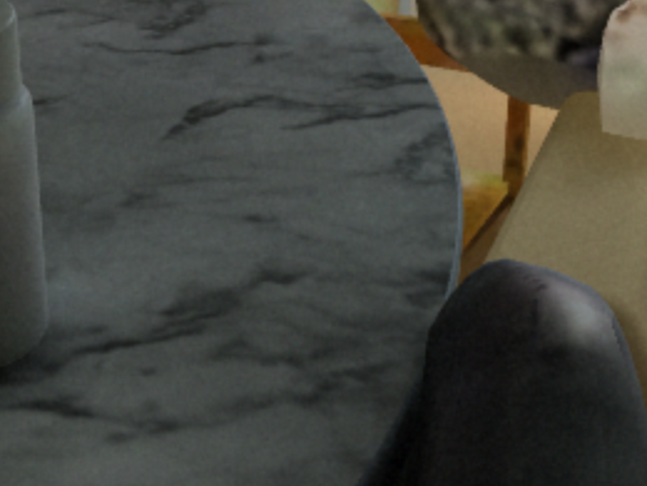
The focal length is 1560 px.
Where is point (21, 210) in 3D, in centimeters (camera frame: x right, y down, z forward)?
(-8.0, -0.9, 40.7)

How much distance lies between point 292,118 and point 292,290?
5.13 inches

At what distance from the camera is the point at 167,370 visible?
425mm

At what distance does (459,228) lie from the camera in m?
0.506

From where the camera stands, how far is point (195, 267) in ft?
1.566

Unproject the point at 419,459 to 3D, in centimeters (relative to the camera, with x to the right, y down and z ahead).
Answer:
(2.5, 5.5, 40.1)

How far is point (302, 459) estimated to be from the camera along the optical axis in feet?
1.276

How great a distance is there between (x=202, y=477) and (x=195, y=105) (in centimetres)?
23.8

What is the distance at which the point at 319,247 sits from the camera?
1.611 ft

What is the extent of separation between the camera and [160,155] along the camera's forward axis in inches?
21.68

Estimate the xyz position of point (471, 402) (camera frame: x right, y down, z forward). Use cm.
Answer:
(3.2, 3.5, 34.4)

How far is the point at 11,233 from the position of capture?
0.406m

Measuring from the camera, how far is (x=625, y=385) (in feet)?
1.037

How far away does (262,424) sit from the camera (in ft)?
1.319
